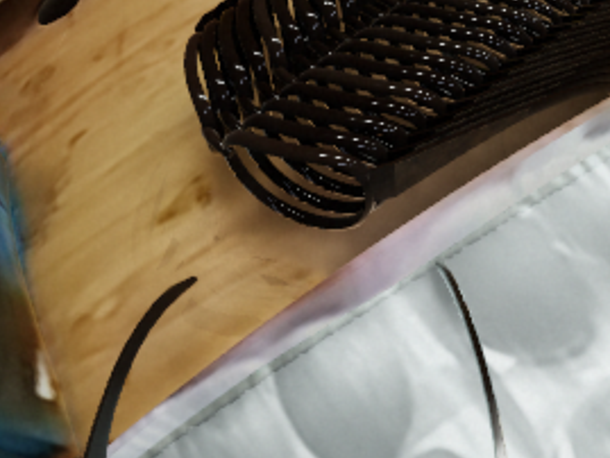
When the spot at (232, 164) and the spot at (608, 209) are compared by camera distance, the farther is the spot at (232, 164).
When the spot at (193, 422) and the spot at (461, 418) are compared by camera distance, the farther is the spot at (193, 422).
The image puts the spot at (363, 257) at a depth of 185 mm.
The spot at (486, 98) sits 196 mm from the camera.
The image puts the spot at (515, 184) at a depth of 191 mm.
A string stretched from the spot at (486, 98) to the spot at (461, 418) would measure 117 mm.
